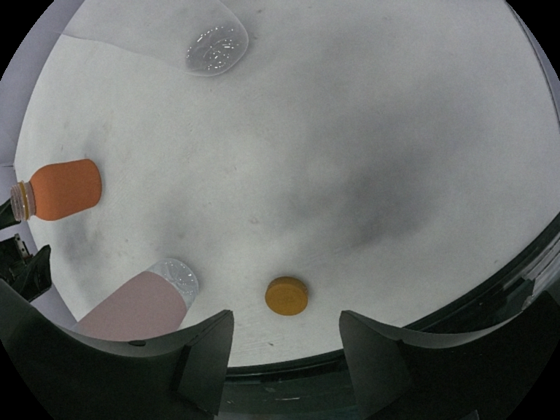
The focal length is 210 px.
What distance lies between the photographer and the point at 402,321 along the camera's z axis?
0.587 ft

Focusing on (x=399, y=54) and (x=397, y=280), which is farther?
(x=397, y=280)

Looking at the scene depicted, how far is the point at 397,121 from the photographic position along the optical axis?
0.135 metres

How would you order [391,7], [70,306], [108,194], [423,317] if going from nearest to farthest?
[391,7], [423,317], [108,194], [70,306]

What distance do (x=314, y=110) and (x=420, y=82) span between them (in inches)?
3.69

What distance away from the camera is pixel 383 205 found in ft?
0.506

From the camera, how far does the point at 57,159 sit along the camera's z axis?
0.690ft

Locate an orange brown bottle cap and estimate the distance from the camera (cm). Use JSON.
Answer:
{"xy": [289, 302], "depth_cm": 17.8}

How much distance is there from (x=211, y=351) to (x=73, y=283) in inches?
19.55

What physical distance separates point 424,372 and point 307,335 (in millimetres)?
187

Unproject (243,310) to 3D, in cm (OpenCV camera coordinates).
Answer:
(-3.9, 10.5, 20.4)

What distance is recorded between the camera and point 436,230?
0.151 m

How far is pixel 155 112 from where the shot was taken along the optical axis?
0.164 m

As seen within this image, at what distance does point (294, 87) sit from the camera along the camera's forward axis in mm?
142

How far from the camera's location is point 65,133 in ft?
0.636

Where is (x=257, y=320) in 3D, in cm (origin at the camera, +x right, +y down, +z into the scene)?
(-2.5, 11.8, 20.5)

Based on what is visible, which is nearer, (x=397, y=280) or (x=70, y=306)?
(x=397, y=280)

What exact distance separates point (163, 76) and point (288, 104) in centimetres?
12.7
